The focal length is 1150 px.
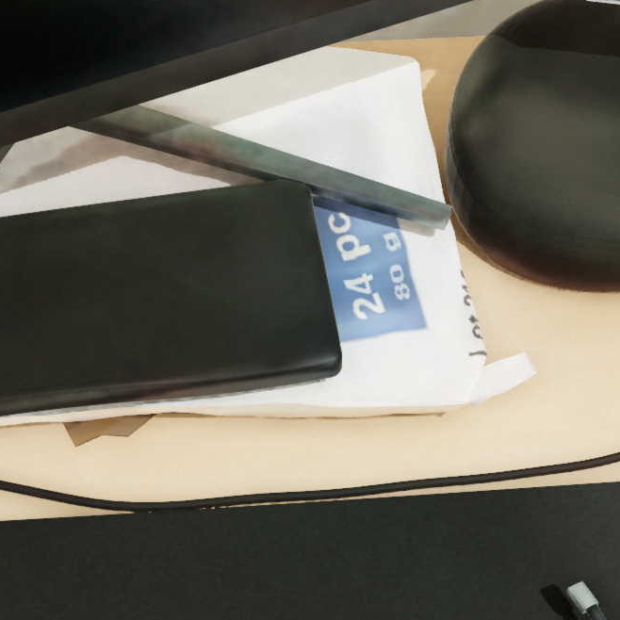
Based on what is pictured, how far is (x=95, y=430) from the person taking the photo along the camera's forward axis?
1.770 feet

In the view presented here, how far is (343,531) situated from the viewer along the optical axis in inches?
19.54

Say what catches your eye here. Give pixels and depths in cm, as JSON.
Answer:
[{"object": "black case", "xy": [553, 103], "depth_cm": 60.2}, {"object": "black cable", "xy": [477, 477], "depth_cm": 51.2}]

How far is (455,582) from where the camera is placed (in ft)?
1.57

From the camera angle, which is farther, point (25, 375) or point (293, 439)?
point (293, 439)

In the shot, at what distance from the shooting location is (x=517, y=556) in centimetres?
48.6

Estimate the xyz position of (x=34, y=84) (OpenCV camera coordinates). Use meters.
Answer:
(-0.114, -0.093, 0.490)

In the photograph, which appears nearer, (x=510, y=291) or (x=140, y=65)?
(x=140, y=65)

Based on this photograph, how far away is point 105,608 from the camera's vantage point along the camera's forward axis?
47.6 cm

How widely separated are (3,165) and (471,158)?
245mm

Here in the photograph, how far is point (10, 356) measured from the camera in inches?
19.79

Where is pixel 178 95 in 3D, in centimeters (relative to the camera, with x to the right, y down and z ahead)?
(-7.2, -11.8, 65.3)

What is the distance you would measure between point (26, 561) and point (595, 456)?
25.9 centimetres

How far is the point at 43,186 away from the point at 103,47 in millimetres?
137

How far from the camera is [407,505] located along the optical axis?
1.654 feet

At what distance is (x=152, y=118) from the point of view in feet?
1.99

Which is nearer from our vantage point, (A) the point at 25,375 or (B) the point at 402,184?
(A) the point at 25,375

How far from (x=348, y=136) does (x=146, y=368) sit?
197mm
